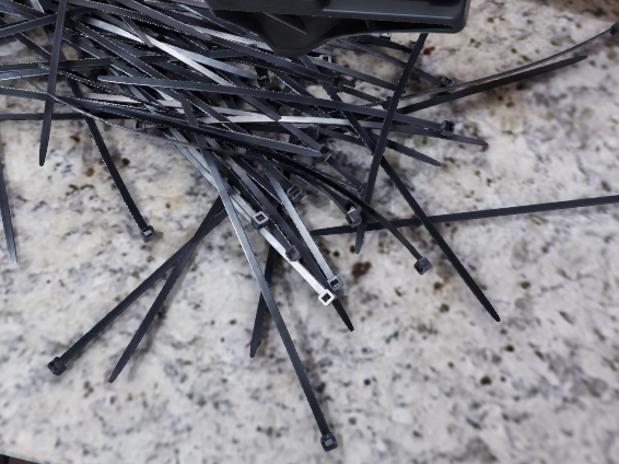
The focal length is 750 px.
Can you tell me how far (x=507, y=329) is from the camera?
40.0 centimetres

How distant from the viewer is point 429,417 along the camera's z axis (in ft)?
1.274

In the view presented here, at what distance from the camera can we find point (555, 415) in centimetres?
38.9

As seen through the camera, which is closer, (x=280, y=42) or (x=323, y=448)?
(x=280, y=42)

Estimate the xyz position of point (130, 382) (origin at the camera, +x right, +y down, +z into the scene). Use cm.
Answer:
(-9.1, 7.6, 39.2)

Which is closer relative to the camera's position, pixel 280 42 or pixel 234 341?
pixel 280 42

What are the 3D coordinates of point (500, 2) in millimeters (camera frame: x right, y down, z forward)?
(118, -142, 452)

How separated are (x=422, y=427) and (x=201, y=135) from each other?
0.188m

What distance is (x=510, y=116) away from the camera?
432 mm

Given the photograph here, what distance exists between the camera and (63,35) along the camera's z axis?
0.421 meters

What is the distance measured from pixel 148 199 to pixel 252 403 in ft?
0.404

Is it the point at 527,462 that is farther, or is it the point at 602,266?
the point at 602,266

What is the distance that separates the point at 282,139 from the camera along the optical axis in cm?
42.7

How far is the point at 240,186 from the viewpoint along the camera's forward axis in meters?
0.407

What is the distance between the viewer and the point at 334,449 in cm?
38.4

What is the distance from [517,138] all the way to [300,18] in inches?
6.91

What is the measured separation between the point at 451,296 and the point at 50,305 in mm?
211

